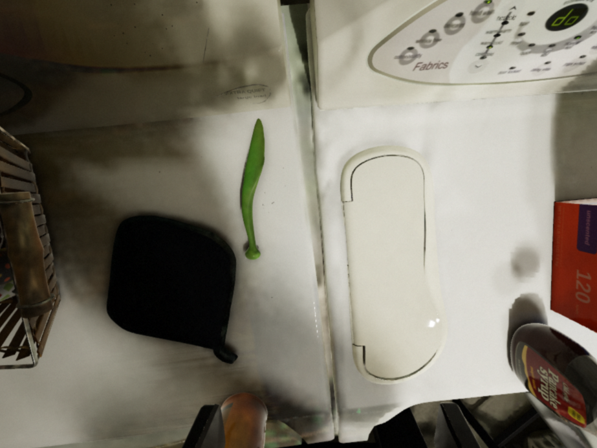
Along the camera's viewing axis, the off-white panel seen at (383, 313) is 15.4 in out.
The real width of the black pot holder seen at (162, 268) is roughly 6.2 in.
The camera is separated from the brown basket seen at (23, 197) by 9.2 in.
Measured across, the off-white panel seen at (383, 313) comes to 3.9 in.
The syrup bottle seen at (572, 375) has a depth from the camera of 12.8 in.
